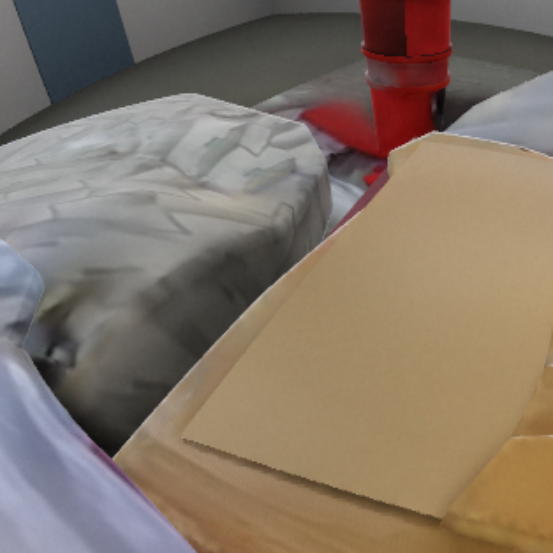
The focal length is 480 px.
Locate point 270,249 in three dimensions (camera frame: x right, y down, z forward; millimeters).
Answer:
(-15, -66, 1172)

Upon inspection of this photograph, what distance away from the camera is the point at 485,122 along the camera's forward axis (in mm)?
875

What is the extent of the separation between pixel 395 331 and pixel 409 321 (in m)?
0.021

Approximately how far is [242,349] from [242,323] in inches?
1.56

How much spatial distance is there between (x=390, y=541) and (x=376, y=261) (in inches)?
13.05

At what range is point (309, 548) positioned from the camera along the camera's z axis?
32.2cm

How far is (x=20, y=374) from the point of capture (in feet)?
1.239

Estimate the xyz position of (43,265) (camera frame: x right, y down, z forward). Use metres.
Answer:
(-0.482, -0.044, 0.935)

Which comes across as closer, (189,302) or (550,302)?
(550,302)

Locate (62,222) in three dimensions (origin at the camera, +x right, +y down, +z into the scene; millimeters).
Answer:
(-492, -144, 1057)

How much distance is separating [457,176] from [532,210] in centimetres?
13.4

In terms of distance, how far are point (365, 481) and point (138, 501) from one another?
0.596 ft

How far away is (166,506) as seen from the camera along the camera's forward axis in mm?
368

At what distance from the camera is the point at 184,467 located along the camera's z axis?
1.298ft

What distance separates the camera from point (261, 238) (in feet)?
3.723

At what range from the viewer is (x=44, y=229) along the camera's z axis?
1.044m

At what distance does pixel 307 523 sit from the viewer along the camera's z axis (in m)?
0.338

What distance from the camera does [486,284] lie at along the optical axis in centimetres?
50.5

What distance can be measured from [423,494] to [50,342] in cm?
68.4
